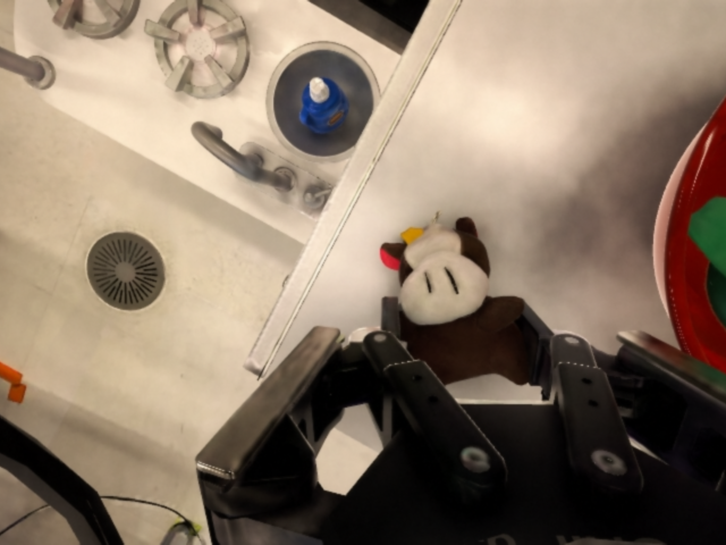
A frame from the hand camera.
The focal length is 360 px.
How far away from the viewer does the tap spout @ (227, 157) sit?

15.1 in.

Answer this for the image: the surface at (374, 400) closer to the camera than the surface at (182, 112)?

Yes.

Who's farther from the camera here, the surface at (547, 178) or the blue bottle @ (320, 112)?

The blue bottle @ (320, 112).

